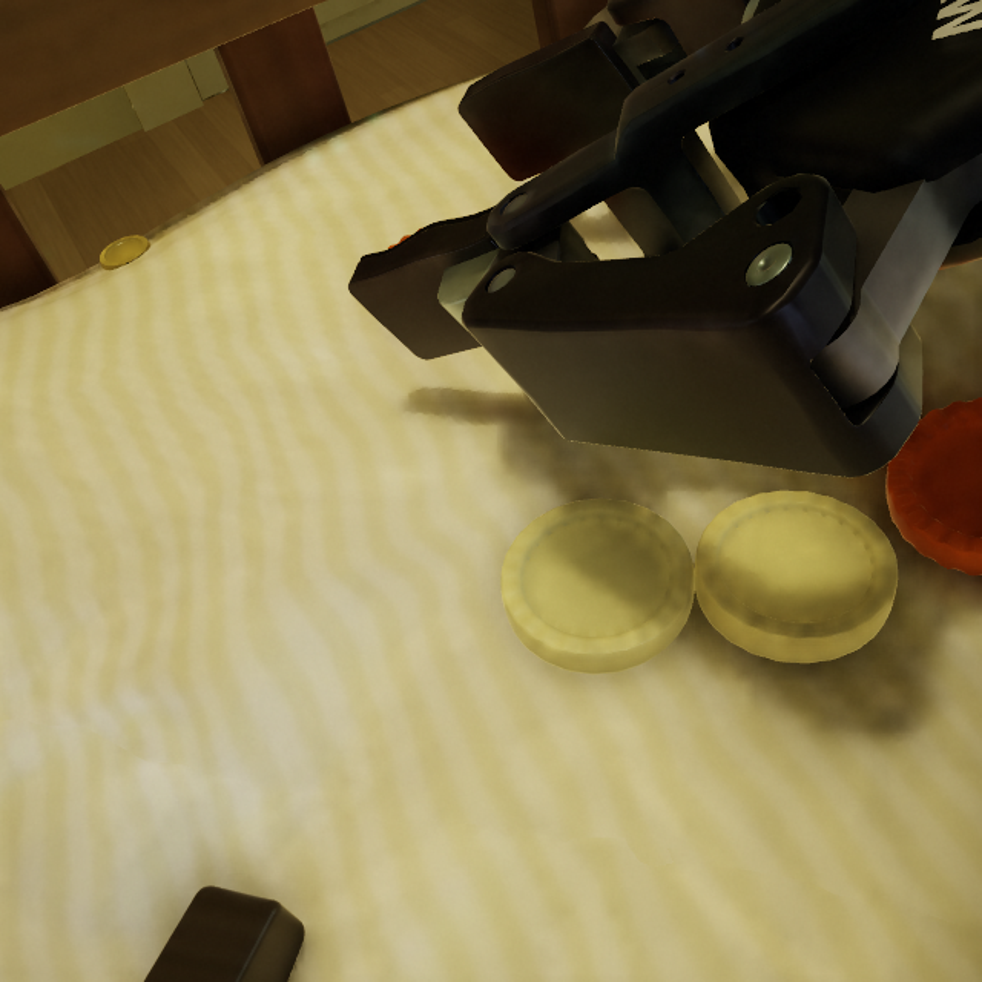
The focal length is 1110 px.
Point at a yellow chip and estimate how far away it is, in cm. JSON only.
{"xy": [794, 605], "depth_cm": 17.7}
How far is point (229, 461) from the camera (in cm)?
21.9
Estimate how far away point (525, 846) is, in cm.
16.7
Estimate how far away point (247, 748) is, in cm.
18.9
